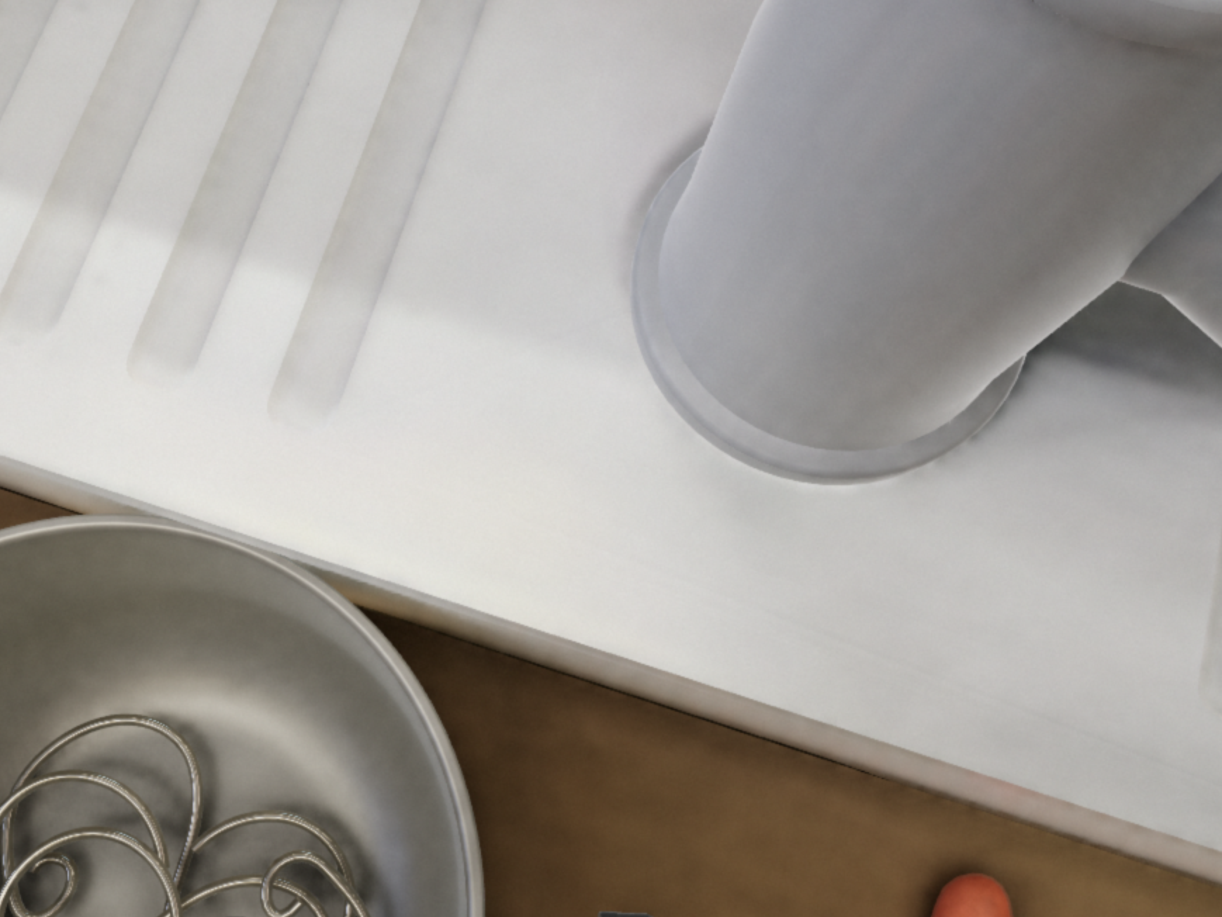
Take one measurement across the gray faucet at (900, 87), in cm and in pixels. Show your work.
Physical size ≈ 3.3 cm
Edges: (761, 4), (1151, 238)
Size in pixels = sqrt((1151 - 761)^2 + (238 - 4)^2) = 455 px
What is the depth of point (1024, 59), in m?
0.064
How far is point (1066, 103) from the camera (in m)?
0.065
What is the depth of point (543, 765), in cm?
21.7
